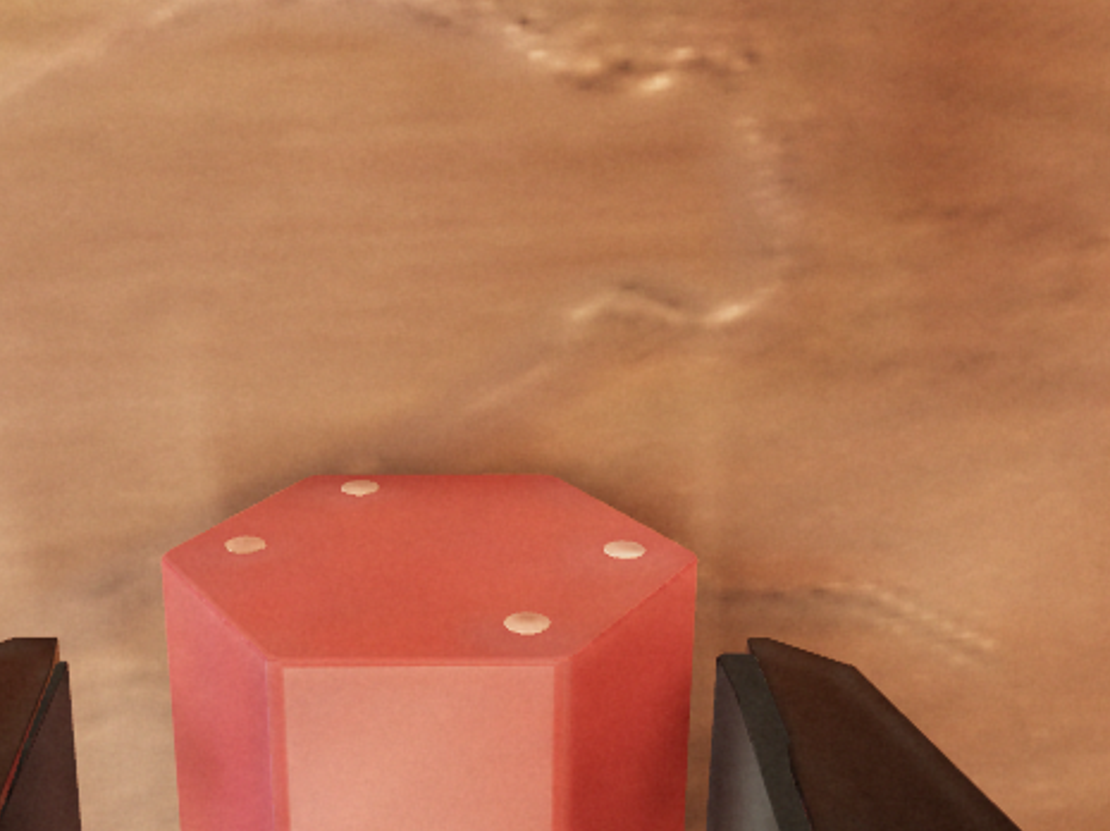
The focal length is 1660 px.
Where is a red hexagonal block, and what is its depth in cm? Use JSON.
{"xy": [378, 636], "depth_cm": 11.9}
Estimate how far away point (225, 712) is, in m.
0.125
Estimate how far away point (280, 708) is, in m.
0.117
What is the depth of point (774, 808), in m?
0.111
